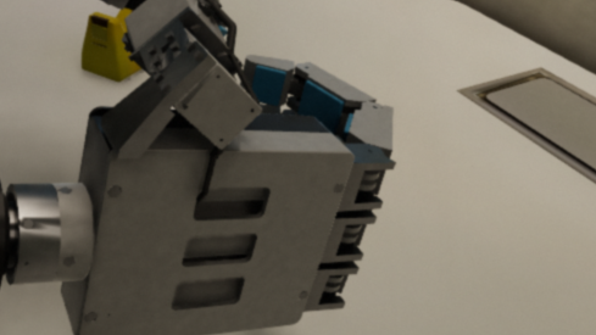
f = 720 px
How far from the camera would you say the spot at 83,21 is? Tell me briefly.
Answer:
The depth is 92.4 centimeters.
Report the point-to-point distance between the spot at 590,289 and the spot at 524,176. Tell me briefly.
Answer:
Somewhere around 15.1 centimeters.
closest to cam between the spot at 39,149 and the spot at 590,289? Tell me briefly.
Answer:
The spot at 590,289 is closer to the camera.
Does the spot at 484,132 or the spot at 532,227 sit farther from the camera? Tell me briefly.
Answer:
The spot at 484,132 is further away.
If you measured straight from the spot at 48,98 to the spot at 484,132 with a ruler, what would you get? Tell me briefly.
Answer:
It comes to 46.4 centimeters.
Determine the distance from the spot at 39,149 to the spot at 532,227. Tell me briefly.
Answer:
Best guess: 45.9 centimeters.
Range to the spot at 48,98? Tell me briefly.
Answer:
The camera is 76.1 centimeters from the spot at 48,98.
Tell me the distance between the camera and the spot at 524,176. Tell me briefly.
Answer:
It's about 69.3 centimeters away.
